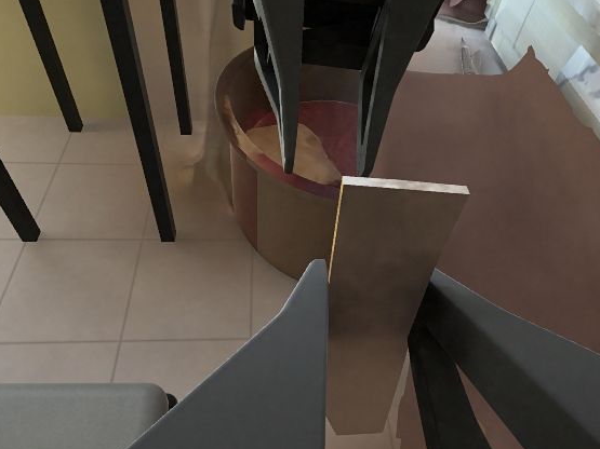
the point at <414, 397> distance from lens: 236 mm
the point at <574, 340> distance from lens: 238 mm
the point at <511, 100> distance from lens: 356 mm
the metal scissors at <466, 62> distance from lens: 441 mm
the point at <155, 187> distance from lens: 1115 mm
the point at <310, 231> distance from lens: 1058 mm
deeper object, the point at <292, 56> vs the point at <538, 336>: the point at <292, 56>
